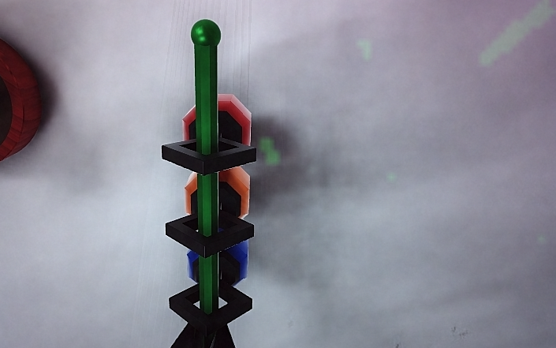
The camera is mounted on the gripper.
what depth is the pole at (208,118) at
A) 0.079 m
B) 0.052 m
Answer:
A)
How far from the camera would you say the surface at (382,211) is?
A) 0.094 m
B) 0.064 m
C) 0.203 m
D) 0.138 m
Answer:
D)
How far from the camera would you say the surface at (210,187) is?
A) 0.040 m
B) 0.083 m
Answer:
B)
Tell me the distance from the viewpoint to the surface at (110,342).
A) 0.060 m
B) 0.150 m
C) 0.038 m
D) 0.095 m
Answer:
B)
